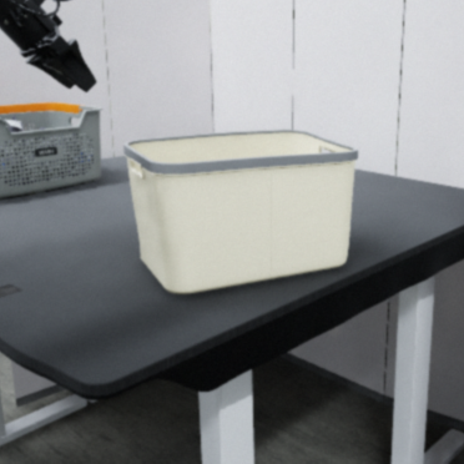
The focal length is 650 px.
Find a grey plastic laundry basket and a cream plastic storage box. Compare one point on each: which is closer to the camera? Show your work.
Grey plastic laundry basket: pixel (90, 135), depth ≈ 168.2 cm
Cream plastic storage box: pixel (232, 211), depth ≈ 97.7 cm
Compare the depths: 97.7 < 168.2
Answer: cream plastic storage box
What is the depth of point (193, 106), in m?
2.29
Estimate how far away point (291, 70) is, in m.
2.06
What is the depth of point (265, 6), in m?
2.09
